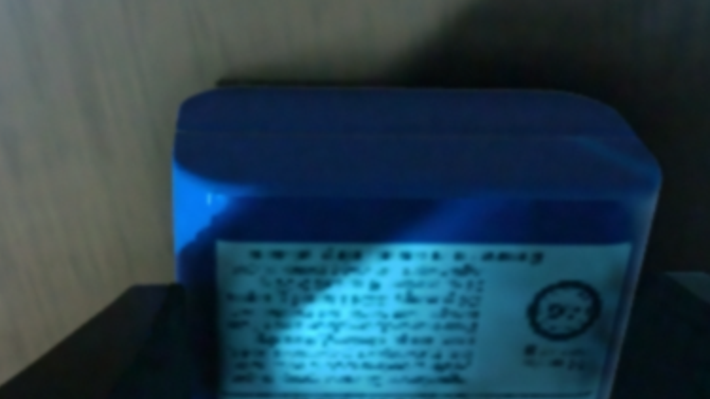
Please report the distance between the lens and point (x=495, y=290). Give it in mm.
81 millimeters

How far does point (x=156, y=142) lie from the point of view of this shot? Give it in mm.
96 millimeters

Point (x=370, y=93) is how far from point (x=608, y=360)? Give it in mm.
31 millimeters

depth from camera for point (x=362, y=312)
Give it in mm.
81 millimeters

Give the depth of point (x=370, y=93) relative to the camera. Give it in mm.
92 millimeters

